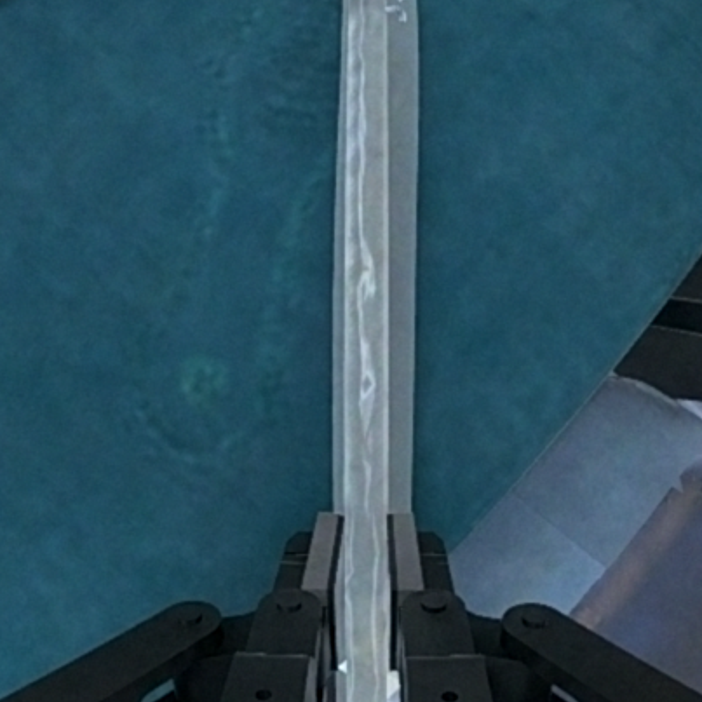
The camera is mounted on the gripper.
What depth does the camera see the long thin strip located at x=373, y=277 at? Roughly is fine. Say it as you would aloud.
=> fifteen centimetres
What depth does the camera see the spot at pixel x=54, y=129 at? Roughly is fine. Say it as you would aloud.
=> eighteen centimetres
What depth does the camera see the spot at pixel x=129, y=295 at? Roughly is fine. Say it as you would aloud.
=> eighteen centimetres
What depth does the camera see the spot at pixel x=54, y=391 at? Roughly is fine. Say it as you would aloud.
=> eighteen centimetres
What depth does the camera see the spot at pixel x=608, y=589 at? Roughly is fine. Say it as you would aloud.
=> thirty-three centimetres
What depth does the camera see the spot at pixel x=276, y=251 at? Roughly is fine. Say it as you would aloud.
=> eighteen centimetres
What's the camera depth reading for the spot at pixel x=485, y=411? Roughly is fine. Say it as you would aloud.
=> eighteen centimetres
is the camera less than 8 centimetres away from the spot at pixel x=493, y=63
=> nope
